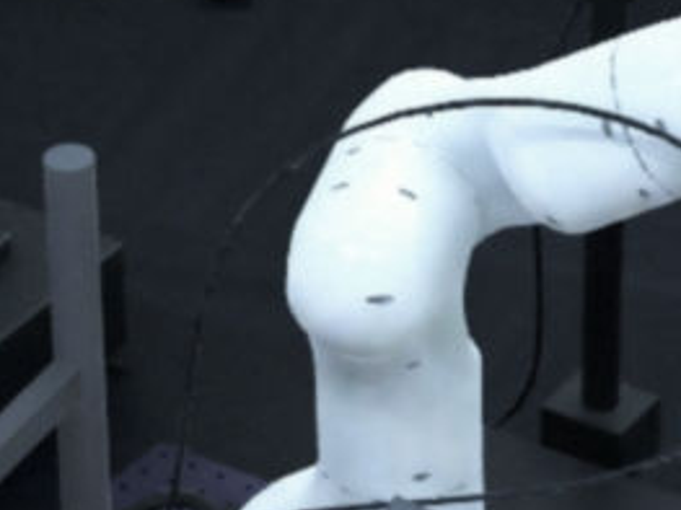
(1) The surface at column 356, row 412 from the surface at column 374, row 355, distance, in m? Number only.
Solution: 0.10
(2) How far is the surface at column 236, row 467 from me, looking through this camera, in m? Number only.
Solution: 3.97
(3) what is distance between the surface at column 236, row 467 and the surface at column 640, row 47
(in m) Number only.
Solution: 0.70
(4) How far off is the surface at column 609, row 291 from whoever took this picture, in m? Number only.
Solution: 3.93
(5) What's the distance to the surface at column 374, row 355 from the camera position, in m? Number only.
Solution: 3.45
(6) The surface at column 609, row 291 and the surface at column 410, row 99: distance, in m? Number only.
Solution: 0.46
